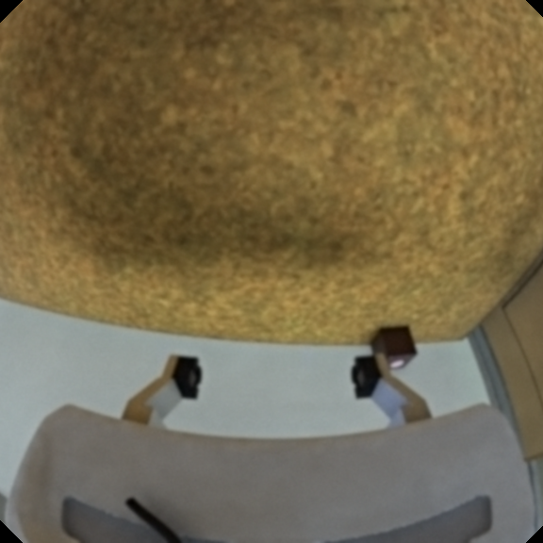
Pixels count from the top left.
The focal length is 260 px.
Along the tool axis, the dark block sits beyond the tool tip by 0.08 m.
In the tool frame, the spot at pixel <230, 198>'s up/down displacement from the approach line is 0.07 m up.
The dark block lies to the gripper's right.
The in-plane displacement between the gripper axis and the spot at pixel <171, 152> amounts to 0.05 m left and 0.10 m up.
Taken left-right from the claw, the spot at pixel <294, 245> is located 0.01 m right.
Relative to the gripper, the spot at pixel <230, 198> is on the left.
